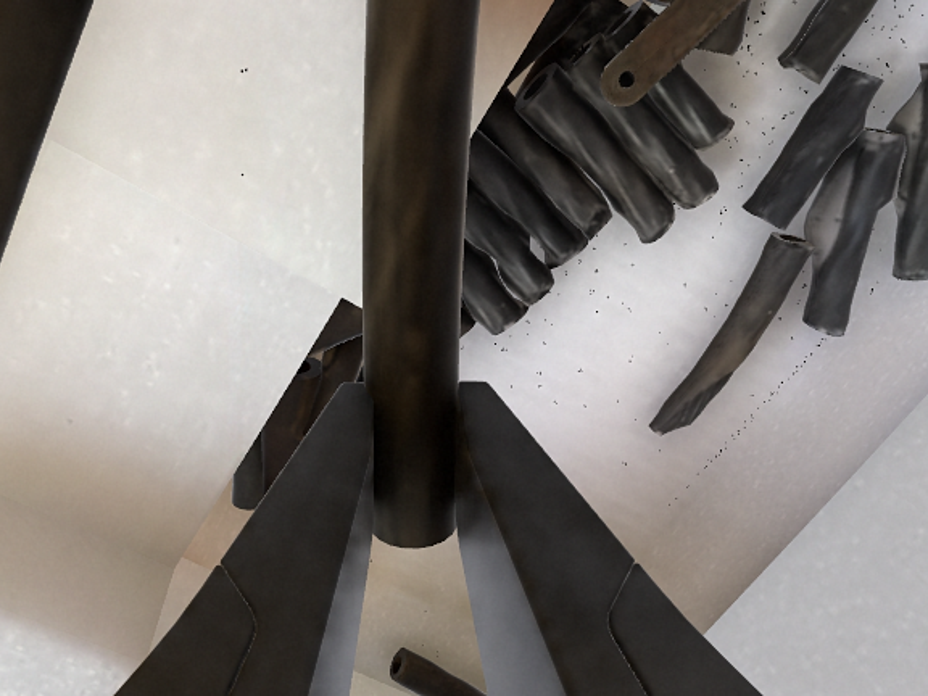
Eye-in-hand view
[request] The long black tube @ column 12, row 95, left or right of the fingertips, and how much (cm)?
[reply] It comes to 4.8 cm to the left.
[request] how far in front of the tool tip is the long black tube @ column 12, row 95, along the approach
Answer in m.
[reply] Close to 0.018 m.
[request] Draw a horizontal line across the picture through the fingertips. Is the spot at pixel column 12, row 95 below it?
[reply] No.
